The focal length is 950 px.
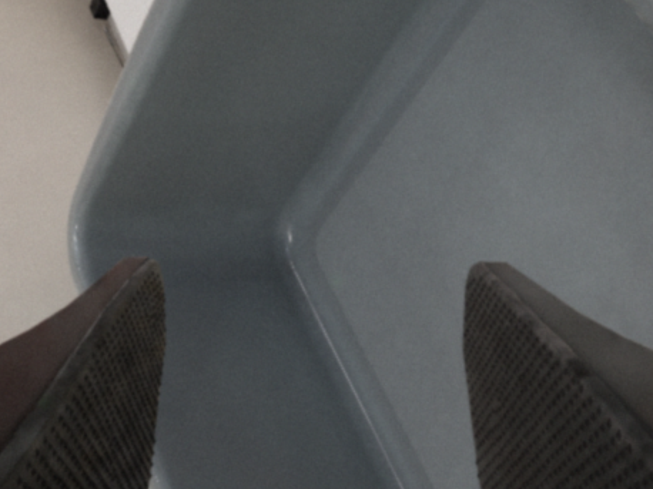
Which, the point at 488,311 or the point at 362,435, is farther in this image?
the point at 362,435

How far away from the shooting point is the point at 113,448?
98 millimetres

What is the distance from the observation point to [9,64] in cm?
79.0

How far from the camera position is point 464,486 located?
0.519m

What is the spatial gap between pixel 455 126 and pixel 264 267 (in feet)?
0.572

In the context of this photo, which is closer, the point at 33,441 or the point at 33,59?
the point at 33,441

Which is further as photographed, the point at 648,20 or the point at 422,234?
the point at 422,234

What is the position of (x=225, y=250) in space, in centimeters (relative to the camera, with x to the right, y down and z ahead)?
(-6.6, 0.4, 61.6)

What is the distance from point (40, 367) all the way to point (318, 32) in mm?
449

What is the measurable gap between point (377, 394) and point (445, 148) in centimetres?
15.5

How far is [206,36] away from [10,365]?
0.424 meters

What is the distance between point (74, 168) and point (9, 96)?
0.087 metres

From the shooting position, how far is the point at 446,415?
528 mm

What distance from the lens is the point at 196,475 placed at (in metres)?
0.503

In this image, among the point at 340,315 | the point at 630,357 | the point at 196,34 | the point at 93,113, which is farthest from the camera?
the point at 93,113

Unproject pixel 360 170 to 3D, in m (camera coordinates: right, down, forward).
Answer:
(0.020, -0.046, 0.582)

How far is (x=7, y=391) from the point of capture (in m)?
0.079

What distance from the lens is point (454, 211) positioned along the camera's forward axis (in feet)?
1.710

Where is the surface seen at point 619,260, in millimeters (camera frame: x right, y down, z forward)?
(134, 7, 441)

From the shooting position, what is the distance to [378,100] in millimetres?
565

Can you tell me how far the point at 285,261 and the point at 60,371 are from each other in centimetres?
55.2

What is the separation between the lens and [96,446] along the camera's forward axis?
0.091 metres

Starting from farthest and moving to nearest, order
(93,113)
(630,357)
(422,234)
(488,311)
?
(93,113), (422,234), (488,311), (630,357)
